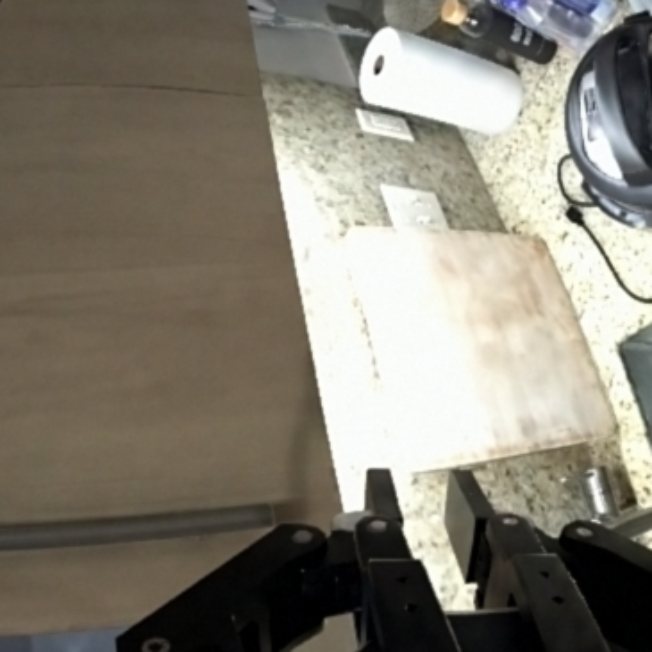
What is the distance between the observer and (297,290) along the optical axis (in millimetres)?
346

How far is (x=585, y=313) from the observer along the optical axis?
798 millimetres

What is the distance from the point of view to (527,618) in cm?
8.0

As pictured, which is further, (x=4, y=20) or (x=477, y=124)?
(x=477, y=124)

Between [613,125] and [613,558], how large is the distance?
0.463 metres

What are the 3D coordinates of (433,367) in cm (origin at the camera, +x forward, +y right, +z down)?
(69.0, 14.4, 5.4)

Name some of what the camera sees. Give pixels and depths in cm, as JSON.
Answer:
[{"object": "light wooden cutting board", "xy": [458, 306], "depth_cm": 75.2}]

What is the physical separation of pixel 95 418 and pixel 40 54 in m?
0.362

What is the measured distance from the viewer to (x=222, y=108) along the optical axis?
0.420 meters

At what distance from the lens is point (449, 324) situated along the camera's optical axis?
732 millimetres

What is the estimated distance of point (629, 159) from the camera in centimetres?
43.4

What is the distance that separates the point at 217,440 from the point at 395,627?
0.212m

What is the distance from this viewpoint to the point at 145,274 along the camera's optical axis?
313 mm

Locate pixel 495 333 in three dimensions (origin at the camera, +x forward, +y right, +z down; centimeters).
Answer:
(74.4, 25.0, 0.7)

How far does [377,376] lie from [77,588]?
20.35 inches

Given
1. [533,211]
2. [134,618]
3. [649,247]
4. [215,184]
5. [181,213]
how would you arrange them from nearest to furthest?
[134,618] < [181,213] < [215,184] < [649,247] < [533,211]

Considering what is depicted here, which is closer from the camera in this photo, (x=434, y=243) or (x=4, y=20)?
(x=4, y=20)

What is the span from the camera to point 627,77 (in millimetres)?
439
